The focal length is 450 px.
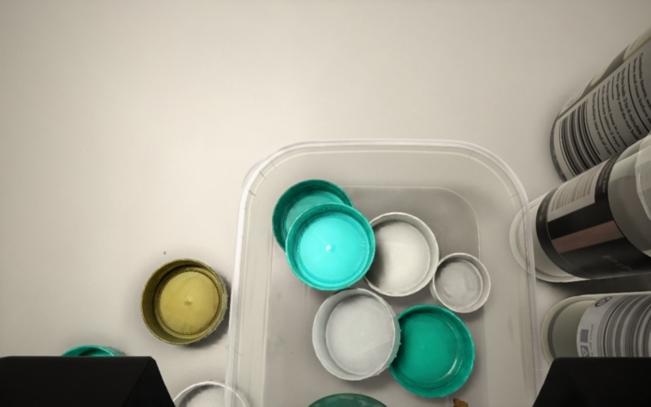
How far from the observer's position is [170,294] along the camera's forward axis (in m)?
0.228

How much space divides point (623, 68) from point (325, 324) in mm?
167

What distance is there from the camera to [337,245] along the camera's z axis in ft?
0.708

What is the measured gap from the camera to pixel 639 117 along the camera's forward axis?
17.0cm

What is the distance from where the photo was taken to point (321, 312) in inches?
8.40

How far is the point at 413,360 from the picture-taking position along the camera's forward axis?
0.705ft

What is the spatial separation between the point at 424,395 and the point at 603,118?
0.142 metres

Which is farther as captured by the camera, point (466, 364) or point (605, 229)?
point (466, 364)

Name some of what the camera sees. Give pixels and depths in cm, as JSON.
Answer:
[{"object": "green cap", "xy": [332, 231], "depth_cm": 21.8}, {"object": "gold cap", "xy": [175, 298], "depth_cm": 22.8}, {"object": "small white cap", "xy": [471, 282], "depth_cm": 22.2}]

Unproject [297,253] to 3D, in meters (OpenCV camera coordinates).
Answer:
(-0.013, 0.024, 0.216)

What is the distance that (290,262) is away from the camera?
204 millimetres

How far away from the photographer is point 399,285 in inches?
8.78

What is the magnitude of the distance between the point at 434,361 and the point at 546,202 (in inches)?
3.51

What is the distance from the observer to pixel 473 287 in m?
0.222

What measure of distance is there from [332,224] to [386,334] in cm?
5.7

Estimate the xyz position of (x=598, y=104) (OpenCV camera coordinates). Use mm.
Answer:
(117, -42, 194)

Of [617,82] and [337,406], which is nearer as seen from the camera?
[337,406]

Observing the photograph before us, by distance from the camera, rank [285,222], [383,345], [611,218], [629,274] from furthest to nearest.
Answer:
[285,222] > [383,345] > [629,274] > [611,218]
